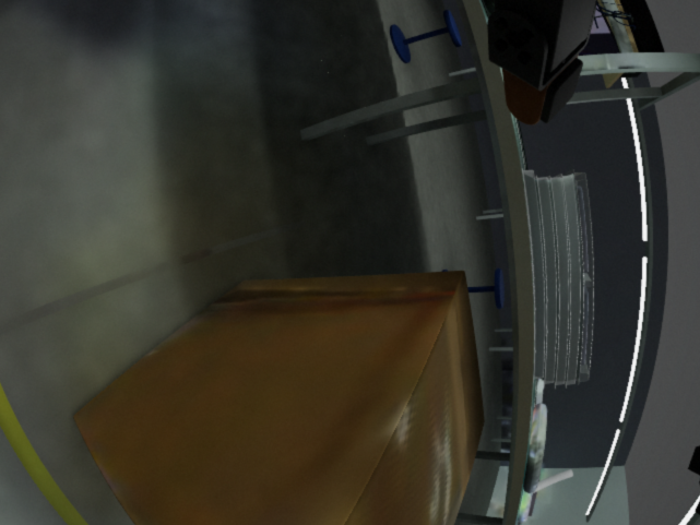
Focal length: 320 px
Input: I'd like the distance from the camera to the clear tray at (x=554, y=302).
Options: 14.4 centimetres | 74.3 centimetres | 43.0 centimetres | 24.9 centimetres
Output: 43.0 centimetres
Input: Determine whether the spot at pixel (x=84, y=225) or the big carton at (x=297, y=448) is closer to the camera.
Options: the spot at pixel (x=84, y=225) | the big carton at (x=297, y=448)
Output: the big carton at (x=297, y=448)
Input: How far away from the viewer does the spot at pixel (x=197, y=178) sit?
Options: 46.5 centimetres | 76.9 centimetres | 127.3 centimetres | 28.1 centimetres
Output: 76.9 centimetres
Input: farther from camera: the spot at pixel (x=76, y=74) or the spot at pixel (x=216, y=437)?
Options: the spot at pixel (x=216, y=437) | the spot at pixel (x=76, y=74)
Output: the spot at pixel (x=76, y=74)
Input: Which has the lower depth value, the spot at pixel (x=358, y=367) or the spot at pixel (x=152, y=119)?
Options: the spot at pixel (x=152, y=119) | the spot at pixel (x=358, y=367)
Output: the spot at pixel (x=358, y=367)
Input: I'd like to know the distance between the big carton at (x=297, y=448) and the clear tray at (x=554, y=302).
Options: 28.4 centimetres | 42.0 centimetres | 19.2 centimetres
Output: 42.0 centimetres
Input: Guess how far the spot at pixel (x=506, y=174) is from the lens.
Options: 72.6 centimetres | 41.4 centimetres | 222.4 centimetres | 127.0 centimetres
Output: 41.4 centimetres
